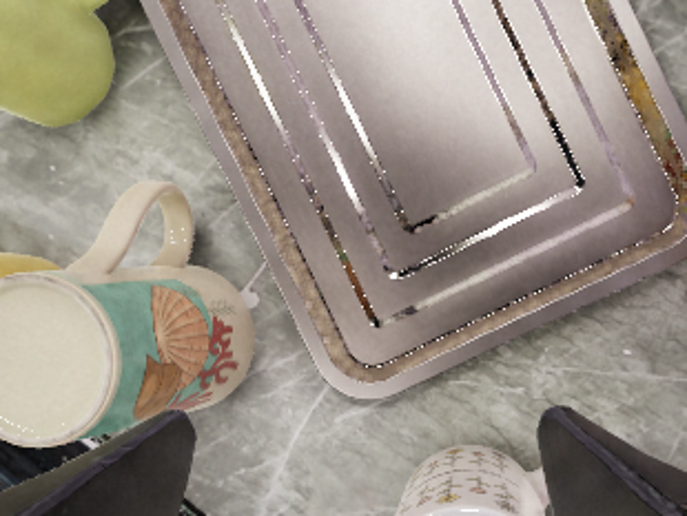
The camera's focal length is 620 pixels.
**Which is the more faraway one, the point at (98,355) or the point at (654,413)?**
The point at (654,413) lies farther out.

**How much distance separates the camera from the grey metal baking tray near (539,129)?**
It's about 14.6 in away.

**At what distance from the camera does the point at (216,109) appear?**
The point at (216,109) sits about 16.0 in away.

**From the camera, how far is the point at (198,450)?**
Its depth is about 16.1 in.

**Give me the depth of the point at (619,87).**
Maybe 14.2 in.

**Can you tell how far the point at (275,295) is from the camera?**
15.9 in from the camera.

